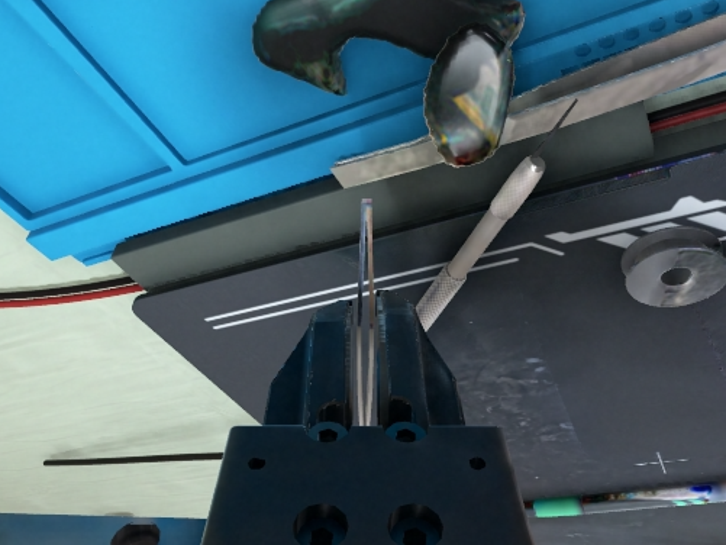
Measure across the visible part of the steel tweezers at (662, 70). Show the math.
Actual size ≈ 1.5 cm
Edge pixels: (651, 40), (671, 91)
Apparent size = √((671 − 651)² + (91 − 40)²) = 55 px
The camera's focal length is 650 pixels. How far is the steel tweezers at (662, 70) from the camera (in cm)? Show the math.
Distance from the camera = focal length × actual size / apparent size = 650 × 1.5 / 55 = 17.7 cm
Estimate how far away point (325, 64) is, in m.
0.184
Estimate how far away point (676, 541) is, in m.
0.376
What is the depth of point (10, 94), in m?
0.211
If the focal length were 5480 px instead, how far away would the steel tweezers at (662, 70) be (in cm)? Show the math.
Distance from the camera = focal length × actual size / apparent size = 5480 × 1.5 / 55 = 149.5 cm
